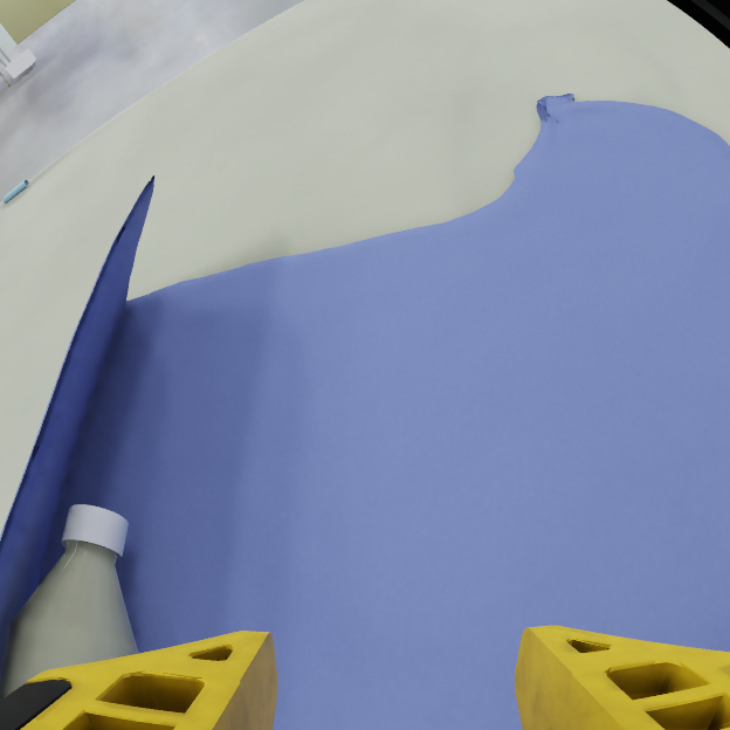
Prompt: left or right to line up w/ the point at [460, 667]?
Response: Right.

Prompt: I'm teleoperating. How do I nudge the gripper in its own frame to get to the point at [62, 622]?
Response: 14.4 centimetres to the left; 11.1 centimetres down; 12.1 centimetres forward.

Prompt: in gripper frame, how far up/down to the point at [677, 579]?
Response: 6.8 centimetres down.

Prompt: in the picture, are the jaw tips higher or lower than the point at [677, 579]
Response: Lower.

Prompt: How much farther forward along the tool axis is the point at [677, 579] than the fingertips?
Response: 9.9 centimetres.

